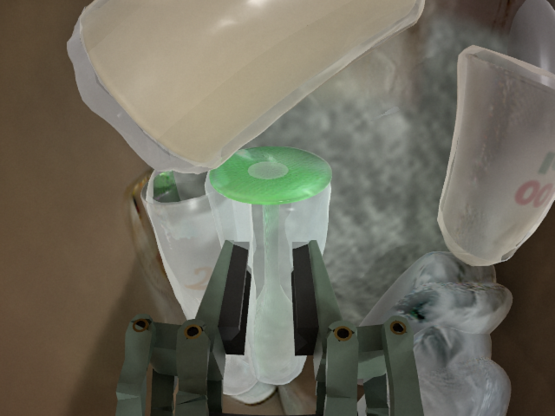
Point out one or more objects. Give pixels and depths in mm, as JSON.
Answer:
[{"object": "translucent cup", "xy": [509, 109], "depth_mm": 82}]

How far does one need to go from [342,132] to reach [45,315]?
169mm

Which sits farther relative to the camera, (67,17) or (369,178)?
(369,178)

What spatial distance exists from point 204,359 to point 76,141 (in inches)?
3.66

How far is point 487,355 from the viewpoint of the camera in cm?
13.7

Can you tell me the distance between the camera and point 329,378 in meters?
0.068

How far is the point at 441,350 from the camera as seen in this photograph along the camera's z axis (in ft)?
0.423

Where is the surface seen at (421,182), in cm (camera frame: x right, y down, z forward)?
(9.8, -1.7, 17.0)

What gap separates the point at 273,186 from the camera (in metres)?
0.119

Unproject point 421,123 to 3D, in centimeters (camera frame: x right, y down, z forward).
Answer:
(9.0, -5.3, 15.0)

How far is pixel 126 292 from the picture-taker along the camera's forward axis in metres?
0.124

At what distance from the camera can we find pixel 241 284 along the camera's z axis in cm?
10.7

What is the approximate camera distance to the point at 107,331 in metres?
0.102

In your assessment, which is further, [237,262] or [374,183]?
[374,183]

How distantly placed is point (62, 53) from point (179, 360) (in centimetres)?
11.5

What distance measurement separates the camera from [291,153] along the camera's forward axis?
149 mm

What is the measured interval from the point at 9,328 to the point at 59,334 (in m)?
0.025

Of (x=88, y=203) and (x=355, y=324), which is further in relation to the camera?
(x=355, y=324)
